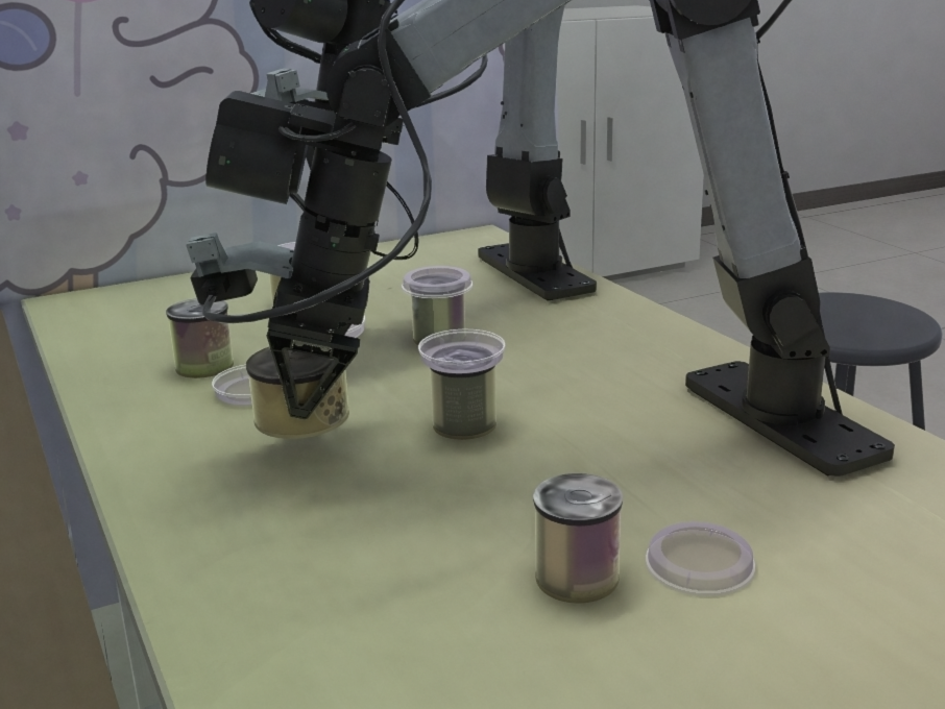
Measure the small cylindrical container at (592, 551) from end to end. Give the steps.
Real size ≈ 8.3 cm
Edges: (577, 473), (577, 603)
Apparent size = 603 - 473 = 130 px
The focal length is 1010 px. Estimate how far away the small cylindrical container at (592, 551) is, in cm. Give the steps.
Depth = focal length × real size / apparent size = 1010 × 8.3 / 130 = 64.5 cm
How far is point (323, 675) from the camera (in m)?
0.583
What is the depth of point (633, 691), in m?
0.568
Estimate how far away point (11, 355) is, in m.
1.039
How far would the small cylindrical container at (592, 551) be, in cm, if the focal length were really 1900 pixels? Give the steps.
Depth = focal length × real size / apparent size = 1900 × 8.3 / 130 = 121.3 cm
